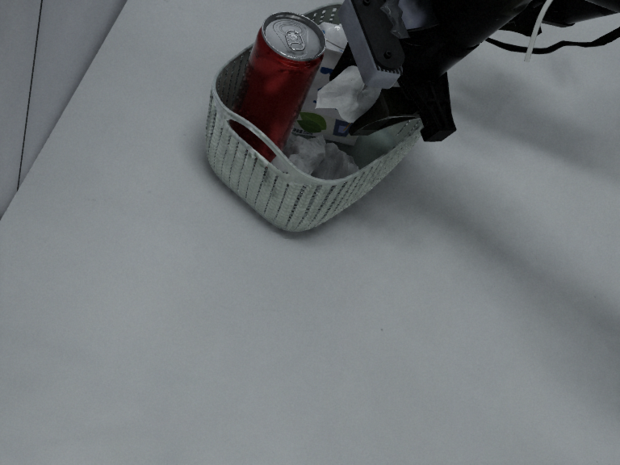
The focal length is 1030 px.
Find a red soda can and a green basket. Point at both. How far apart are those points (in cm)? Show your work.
Red soda can: at (284, 82), depth ≈ 83.1 cm
Green basket: at (312, 211), depth ≈ 85.8 cm
Offset across the image ≈ 10.6 cm
Depth offset = 85.8 - 83.1 = 2.7 cm
Total distance = sqrt(offset across the image^2 + depth offset^2) = sqrt(10.6^2 + 2.7^2) = 10.9 cm
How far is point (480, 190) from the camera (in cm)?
100.4
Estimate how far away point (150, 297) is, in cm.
82.0
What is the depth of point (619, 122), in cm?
113.3
